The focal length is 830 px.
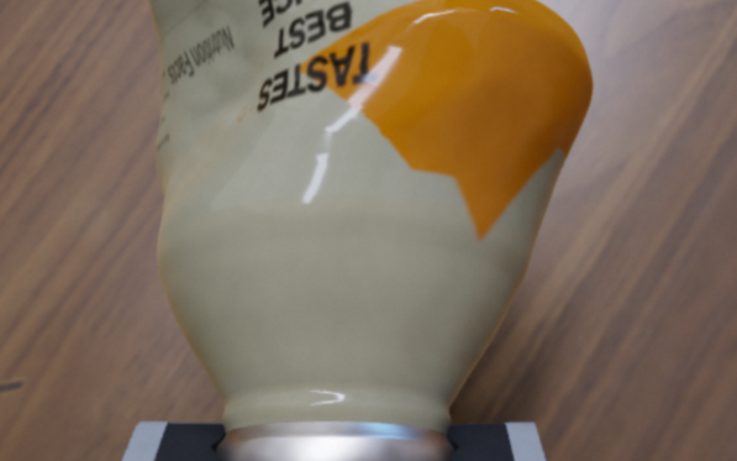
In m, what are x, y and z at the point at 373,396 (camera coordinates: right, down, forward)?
(0.001, 0.024, 0.120)

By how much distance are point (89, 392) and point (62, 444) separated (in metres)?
0.016

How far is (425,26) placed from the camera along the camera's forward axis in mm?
114

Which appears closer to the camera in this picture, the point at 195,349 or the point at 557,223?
the point at 195,349

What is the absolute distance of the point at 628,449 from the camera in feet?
0.706

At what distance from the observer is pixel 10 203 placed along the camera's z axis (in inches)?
9.71

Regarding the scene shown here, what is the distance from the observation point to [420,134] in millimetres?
115

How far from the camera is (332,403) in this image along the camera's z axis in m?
0.118

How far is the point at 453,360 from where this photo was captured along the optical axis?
127mm

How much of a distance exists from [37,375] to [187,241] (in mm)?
136

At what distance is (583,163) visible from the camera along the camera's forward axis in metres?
0.230

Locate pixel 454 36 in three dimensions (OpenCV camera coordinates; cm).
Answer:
(1.2, -2.6, 11.4)

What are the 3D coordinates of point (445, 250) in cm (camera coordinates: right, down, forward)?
(1.1, 0.3, 11.9)

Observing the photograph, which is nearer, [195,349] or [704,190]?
[195,349]

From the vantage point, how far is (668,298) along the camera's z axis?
22.1 cm

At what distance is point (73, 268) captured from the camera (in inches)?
9.48

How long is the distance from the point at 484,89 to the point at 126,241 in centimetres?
15.4

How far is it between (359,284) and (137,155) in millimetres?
148

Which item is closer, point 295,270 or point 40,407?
point 295,270

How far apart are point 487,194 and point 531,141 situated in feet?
0.035

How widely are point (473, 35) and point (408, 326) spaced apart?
42 millimetres
